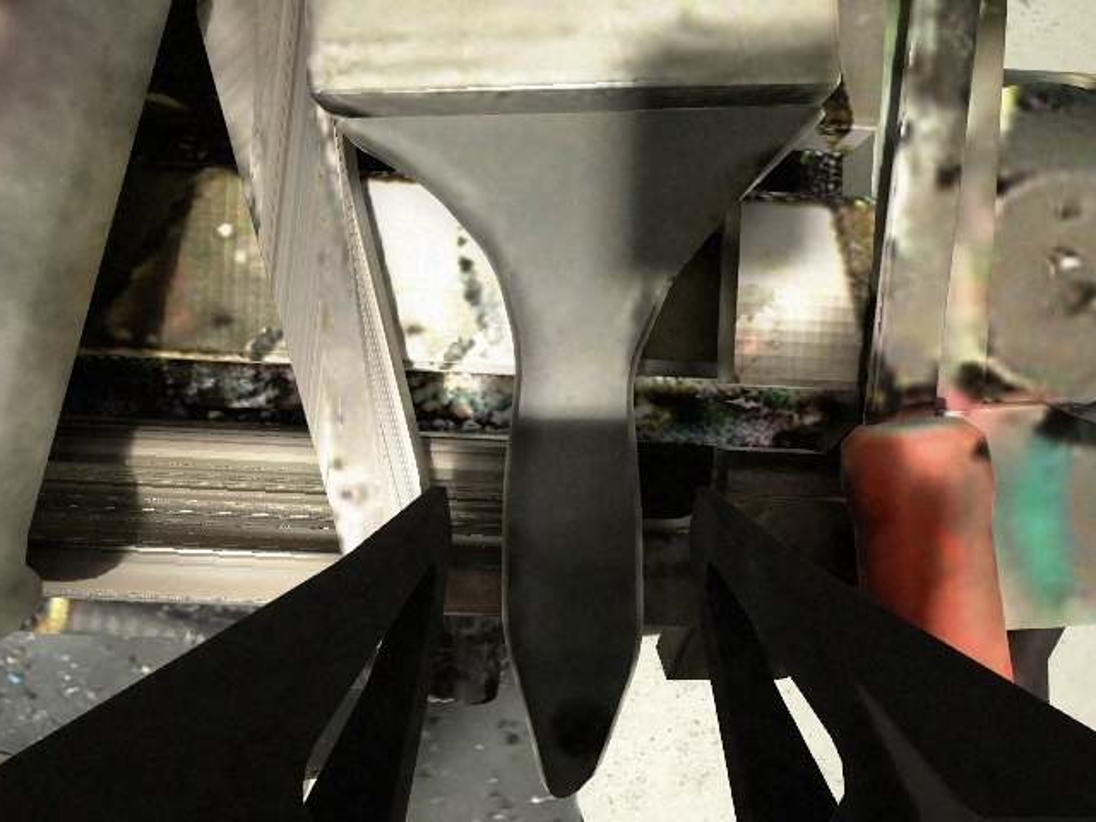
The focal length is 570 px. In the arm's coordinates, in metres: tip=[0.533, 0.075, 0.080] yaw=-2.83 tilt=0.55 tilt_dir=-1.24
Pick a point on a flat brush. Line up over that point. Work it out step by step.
Flat brush: at (629, 105)
Spot straight below the gripper: (571, 504)
Error right in the picture: about 0.012 m
Error up in the picture: about 0.084 m
Picture right, in the arm's axes = (cos(yaw), sin(yaw)) = (cos(-2.83), sin(-2.83)) = (-0.952, -0.307)
Picture up, in the arm's axes = (-sin(yaw), cos(yaw)) = (0.307, -0.952)
Move = error right * picture right + error up * picture up = 0.012 * (-0.952, -0.307) + 0.084 * (0.307, -0.952) = (0.014, -0.084) m
Target = tip + move = (0.533, 0.075) + (0.014, -0.084) = (0.547, -0.009) m
Length of the move = sqrt(0.014^2 + (-0.084)^2) = 0.085 m
Lined up to begin with (within 0.02 m)? 0.085 >= 0.02, so no
